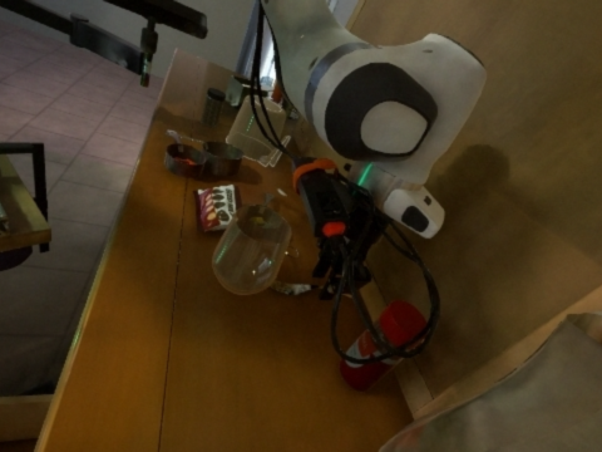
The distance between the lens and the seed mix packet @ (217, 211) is 50.8 centimetres.
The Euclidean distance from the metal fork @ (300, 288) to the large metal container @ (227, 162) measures 29.9 centimetres.
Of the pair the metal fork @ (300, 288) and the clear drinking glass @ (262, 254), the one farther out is the metal fork.
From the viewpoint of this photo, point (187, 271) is 43.3 centimetres away.
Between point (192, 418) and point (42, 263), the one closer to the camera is point (192, 418).
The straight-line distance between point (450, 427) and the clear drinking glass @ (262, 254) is 24.7 centimetres.
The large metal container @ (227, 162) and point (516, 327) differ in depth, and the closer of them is point (516, 327).
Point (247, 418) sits 32.2 centimetres from the camera.
